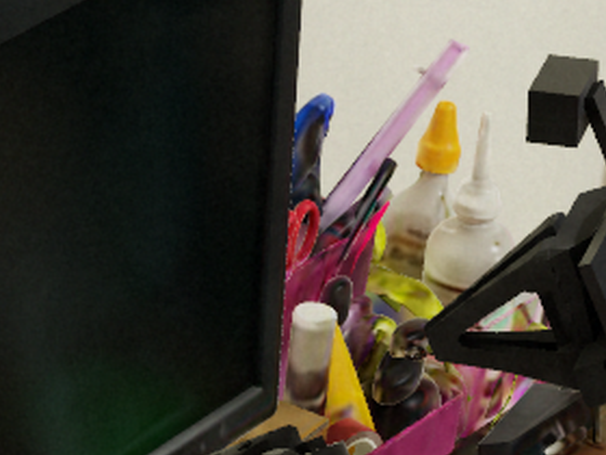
Q1. Let me know the depth of the glue stick seen at (301, 371). Report lengths in feet. No need to be exact.
A1. 8 ft.

Q2. The black stapler seen at (511, 436) is how far from the camera, in feet? No need to be exact.
A2. 8 ft.

Q3. Can you tell if the lilac stick seen at (407, 105) is more than 19 ft away from the camera?
A3. No.

Q4. In this photo, does pixel (446, 378) lie less than 14 ft from the point the shot was taken from?
A4. Yes.

Q5. What's the camera's distance to pixel (427, 267), in feet? No need to be exact.
A5. 8 ft.

